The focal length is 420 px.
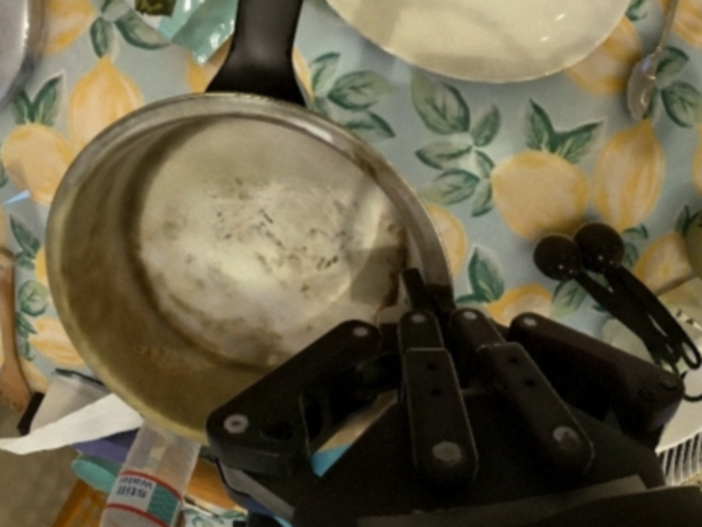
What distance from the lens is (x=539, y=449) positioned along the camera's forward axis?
0.072 metres

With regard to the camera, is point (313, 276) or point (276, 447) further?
point (313, 276)

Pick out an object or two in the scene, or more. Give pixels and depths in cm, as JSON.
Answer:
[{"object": "water bottle", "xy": [127, 526], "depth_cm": 25.2}, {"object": "black measuring spoons", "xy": [625, 303], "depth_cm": 25.3}]

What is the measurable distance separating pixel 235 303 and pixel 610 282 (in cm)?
25.3

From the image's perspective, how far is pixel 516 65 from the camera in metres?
0.219

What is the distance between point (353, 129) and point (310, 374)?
0.200m

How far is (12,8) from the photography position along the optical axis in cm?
18.9

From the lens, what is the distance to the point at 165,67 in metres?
0.242

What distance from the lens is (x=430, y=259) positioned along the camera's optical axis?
0.453 ft

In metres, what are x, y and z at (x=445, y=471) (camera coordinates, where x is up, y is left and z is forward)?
(-0.037, -0.017, 0.068)

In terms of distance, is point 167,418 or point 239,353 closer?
point 167,418

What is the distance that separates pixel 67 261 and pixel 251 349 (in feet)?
0.365

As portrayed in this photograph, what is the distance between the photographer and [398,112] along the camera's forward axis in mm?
260

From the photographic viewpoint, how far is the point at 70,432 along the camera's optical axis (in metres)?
0.321

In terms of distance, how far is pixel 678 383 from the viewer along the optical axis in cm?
8.7

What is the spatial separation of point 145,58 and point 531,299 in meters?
0.344

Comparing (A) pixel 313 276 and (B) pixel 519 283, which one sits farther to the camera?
(B) pixel 519 283

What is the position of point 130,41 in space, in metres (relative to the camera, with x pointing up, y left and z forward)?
(0.151, 0.148, 0.231)
